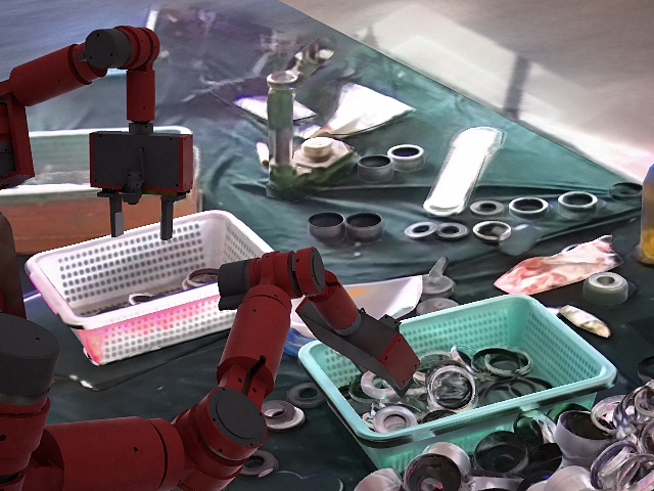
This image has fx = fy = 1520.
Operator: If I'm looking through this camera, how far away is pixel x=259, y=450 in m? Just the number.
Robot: 2.03
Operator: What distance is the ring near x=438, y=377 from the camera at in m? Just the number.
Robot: 2.13
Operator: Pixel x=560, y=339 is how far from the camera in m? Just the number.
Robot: 2.12
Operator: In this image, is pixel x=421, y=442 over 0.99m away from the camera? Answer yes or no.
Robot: yes
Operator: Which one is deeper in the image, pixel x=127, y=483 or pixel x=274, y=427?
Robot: pixel x=274, y=427
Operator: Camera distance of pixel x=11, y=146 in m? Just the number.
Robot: 2.29
